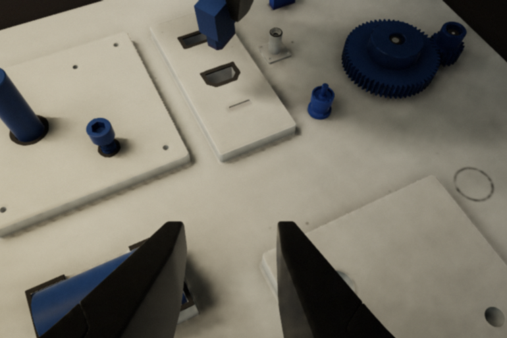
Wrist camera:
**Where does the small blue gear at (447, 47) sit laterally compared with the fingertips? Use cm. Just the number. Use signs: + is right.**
13.2

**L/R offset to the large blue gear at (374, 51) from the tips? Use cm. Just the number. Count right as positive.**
8.2

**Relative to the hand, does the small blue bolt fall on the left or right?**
left

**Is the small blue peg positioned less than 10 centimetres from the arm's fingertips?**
no

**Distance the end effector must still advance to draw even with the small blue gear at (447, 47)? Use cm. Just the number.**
19.4

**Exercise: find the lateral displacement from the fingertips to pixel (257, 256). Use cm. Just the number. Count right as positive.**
0.8

